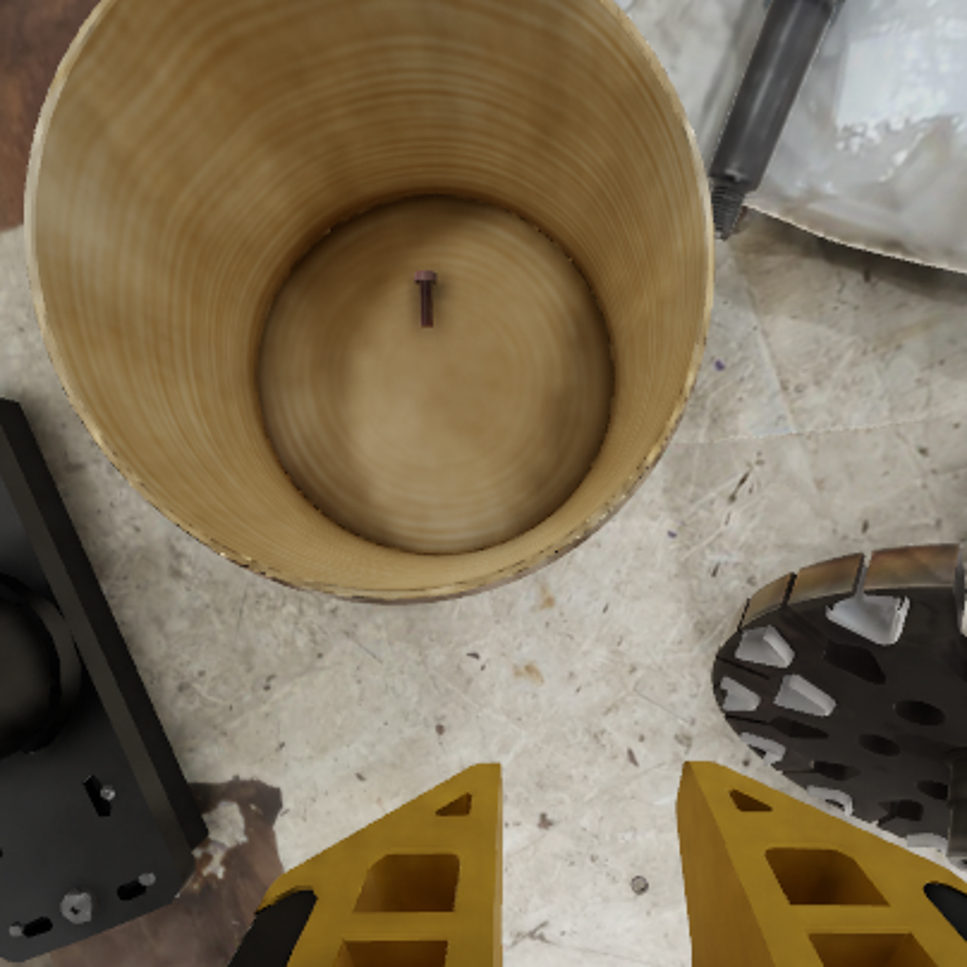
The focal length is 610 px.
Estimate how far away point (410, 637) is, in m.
0.239
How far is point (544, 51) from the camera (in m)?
0.149
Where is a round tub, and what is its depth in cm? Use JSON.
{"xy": [448, 51], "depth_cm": 15.8}
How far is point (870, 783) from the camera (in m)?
0.213
